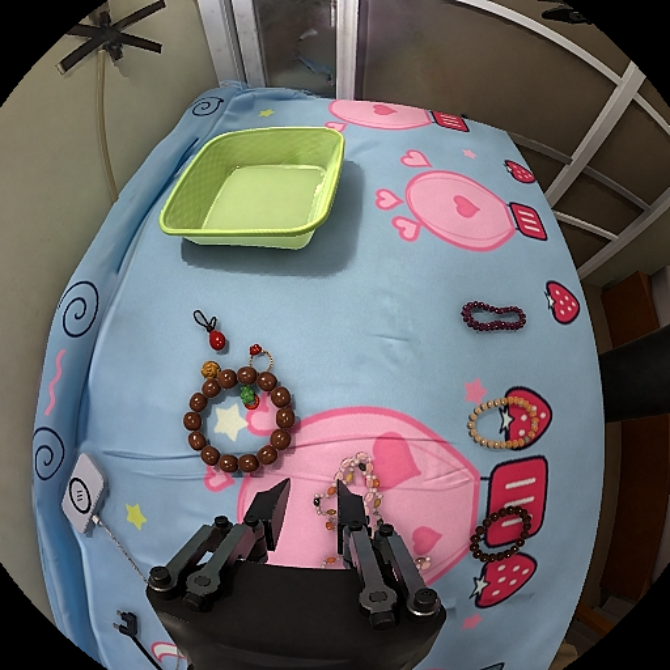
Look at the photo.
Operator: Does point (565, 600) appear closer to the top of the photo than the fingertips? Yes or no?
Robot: no
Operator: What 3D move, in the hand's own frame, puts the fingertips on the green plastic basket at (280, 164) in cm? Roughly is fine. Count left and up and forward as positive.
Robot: 6, 33, 15
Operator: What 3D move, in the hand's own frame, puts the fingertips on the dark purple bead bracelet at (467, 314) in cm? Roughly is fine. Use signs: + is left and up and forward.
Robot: -14, 12, 8
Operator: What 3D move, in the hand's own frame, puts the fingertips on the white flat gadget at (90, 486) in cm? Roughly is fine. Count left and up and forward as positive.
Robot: 25, -7, 2
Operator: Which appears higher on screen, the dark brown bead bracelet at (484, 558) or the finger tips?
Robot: the finger tips
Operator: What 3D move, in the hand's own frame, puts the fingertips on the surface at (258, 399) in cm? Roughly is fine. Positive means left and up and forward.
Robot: 5, 4, 7
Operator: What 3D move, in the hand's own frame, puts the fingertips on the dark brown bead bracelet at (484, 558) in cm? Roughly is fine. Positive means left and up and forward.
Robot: -15, -11, 1
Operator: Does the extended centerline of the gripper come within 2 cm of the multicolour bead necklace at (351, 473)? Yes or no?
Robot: no
